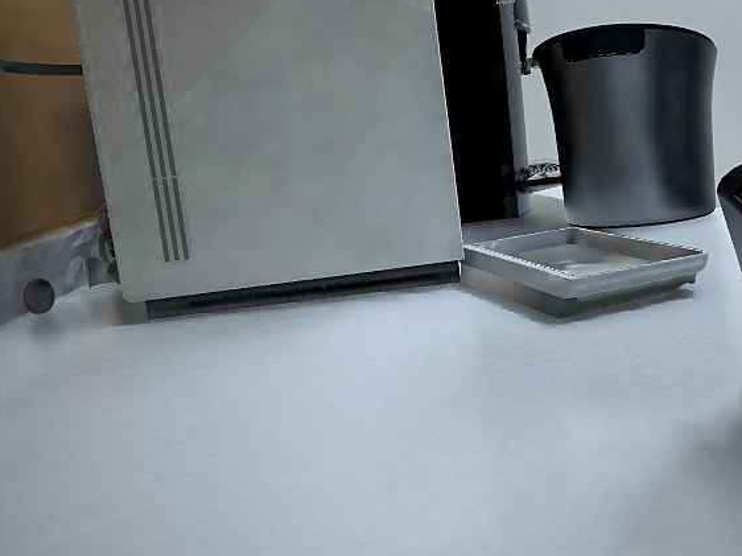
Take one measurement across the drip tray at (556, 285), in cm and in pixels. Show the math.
True size ≈ 15.6 cm
Edge pixels: (476, 287), (703, 249)
Size in pixels = √((703 − 476)² + (287 − 249)²) = 230 px
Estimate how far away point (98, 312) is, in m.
0.678
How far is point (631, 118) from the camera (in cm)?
78.3
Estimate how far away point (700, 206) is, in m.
0.814
